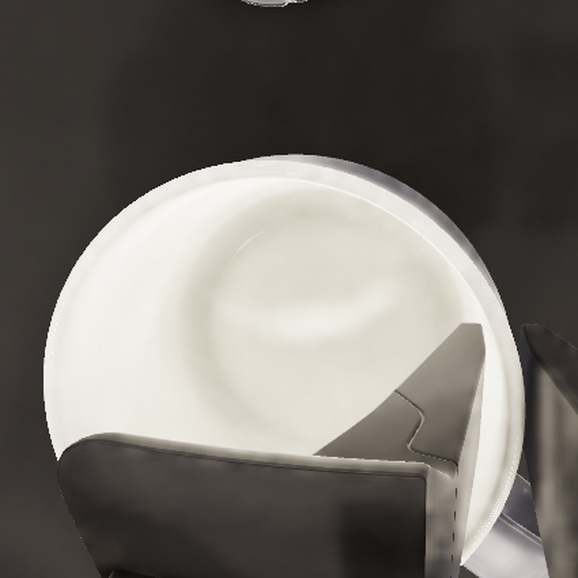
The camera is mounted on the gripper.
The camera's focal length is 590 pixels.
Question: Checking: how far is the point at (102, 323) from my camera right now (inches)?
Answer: 4.6 inches

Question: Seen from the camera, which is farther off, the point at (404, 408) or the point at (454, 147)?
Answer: the point at (454, 147)

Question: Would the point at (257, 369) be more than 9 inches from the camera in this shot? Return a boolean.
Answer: false

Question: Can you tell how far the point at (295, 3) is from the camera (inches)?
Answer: 8.1 inches

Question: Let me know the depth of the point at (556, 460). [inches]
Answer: 2.9 inches

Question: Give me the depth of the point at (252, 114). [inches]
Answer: 8.4 inches

